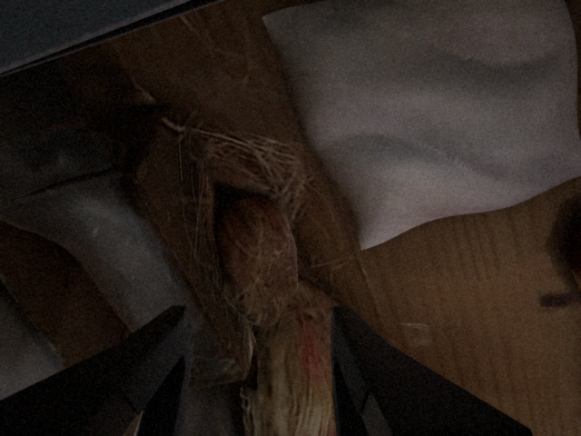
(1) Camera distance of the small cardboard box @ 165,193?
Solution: 27.3 centimetres.
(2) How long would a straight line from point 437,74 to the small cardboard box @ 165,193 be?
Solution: 14.2 centimetres.
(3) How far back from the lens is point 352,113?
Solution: 29.7 centimetres.
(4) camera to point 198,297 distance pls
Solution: 30.1 centimetres.
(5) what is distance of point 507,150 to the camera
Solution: 30.1 centimetres.
